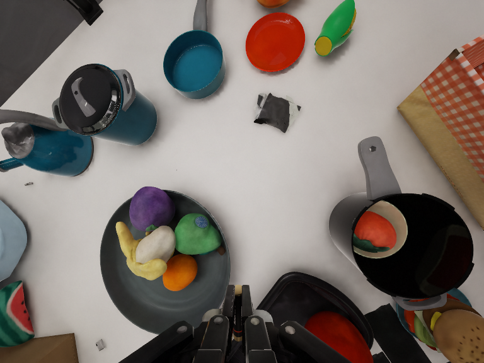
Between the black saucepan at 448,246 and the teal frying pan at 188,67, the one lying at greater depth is the teal frying pan.
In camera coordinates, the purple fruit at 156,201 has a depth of 22 centimeters.
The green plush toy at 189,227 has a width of 7 centimeters.
